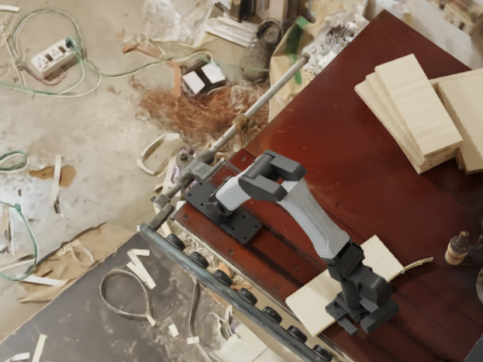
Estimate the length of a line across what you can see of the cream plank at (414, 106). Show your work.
Actual size ≈ 11.4 cm
Endpoints: (399, 115), (437, 94)
Size in the image = √((437 − 399)² + (115 − 94)²) = 43 px
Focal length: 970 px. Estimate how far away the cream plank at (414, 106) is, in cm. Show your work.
Depth = focal length × actual size ÷ size in the image = 970 × 11.4 ÷ 43 = 257.2 cm
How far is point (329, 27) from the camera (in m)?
3.081
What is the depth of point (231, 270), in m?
3.324
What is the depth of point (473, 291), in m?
2.339
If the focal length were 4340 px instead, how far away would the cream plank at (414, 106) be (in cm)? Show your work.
Depth = focal length × actual size ÷ size in the image = 4340 × 11.4 ÷ 43 = 1150.6 cm
